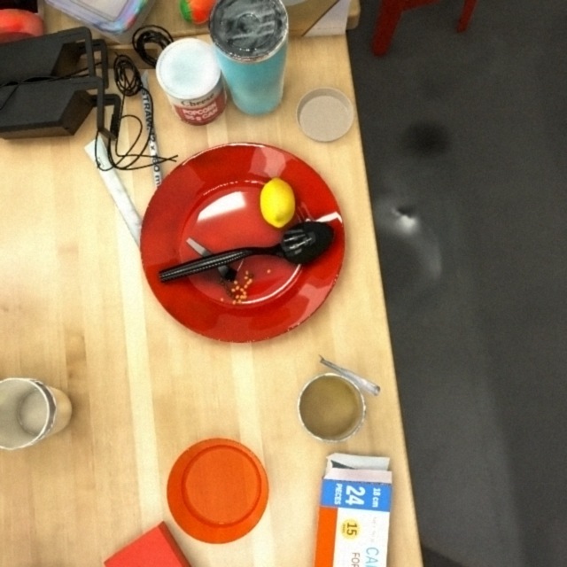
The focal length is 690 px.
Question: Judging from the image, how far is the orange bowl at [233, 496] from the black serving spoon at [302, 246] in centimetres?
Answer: That's roughly 32.2 cm.

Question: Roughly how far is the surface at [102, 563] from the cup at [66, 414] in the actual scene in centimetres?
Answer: My estimate is 18.7 cm.

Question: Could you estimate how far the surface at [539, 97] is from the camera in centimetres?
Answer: Roughly 196.2 cm.

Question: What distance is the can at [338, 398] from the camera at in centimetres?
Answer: Around 85.2 cm.

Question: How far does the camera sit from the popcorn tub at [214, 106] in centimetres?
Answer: Its depth is about 88.4 cm.

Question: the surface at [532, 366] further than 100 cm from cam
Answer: yes

